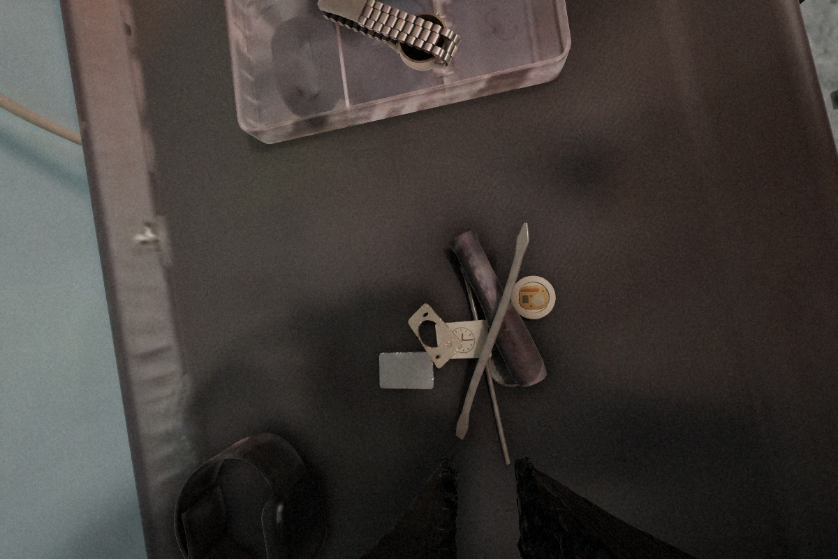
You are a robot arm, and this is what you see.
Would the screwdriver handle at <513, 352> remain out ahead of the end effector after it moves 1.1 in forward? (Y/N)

Y.

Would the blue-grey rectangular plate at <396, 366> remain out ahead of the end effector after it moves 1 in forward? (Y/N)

Y.

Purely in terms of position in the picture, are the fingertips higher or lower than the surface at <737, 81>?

Lower.

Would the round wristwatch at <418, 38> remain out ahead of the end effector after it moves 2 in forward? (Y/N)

Y.

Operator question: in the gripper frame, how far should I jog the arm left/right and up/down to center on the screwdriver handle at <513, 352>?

Right 0.8 in and up 0.7 in.

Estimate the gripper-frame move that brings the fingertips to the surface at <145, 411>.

Left 7.0 in, down 0.9 in and forward 3.4 in.

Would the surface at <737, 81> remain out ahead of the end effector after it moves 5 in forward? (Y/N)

N.

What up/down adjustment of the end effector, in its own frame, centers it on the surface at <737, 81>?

Up 5.5 in.

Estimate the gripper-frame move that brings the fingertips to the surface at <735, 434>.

Right 5.0 in, down 0.8 in and forward 2.4 in.

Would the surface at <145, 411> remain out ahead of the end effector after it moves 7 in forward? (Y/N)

N.

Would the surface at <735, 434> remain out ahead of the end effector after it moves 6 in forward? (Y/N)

N.

